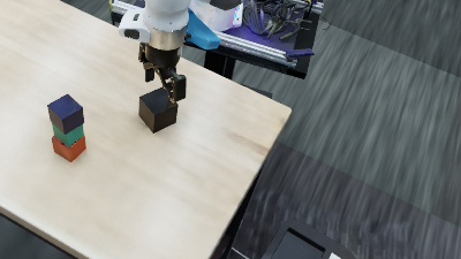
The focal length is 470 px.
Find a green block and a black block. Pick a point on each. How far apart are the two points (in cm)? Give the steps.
Green block: at (66, 141), depth ≈ 97.4 cm
Black block: at (153, 104), depth ≈ 107.1 cm
Offset across the image ≈ 19.0 cm
Depth offset = 107.1 - 97.4 = 9.7 cm
Straight-line distance = √(offset across the image² + depth offset²) = √(19.0² + 9.7²) = 21.3 cm
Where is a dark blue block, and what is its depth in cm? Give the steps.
Location: (60, 114)
Edges: (57, 99), (75, 128)
Size in the image = √((75 - 57)² + (128 - 99)²) = 34 px
True size ≈ 6.9 cm
Distance = focal length · true size / size in the image = 470 · 6.9 / 34 = 95.4 cm
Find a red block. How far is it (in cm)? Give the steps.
Location: (61, 150)
Edges: (53, 149), (86, 148)
Size in the image = √((86 - 53)² + (149 - 148)²) = 33 px
True size ≈ 7.0 cm
Distance = focal length · true size / size in the image = 470 · 7.0 / 33 = 99.7 cm
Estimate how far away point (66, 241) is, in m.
0.912
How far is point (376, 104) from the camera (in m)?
2.706
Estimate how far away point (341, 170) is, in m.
2.373
